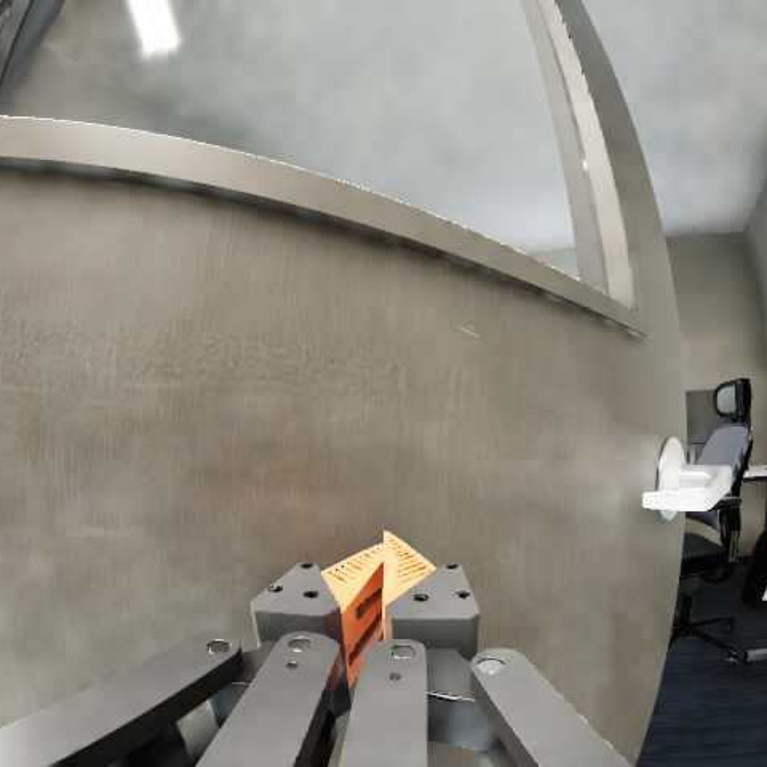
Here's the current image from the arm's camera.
(1) For alignment with the spot at 540,537, what lateral step should the arm take? Use meters.
Solution: Right 0.085 m
(2) Along the gripper's forward direction, how far do the fingertips have left to the spot at 382,457? Use meters.
Solution: 0.029 m
(3) Is the spot at 633,649 leftwards compared to the claw?
Solution: No
(4) sideways + vertical offset from gripper axis to the spot at 382,457
Use meters.
Solution: Left 0.003 m, up 0.038 m
(5) Compute the depth of the spot at 540,537 in camera coordinates. Use meters.
Solution: 0.230 m
(6) If the end effector travels 0.09 m straight along where it's pointed, does it stop short of the spot at 633,649?
Solution: Yes
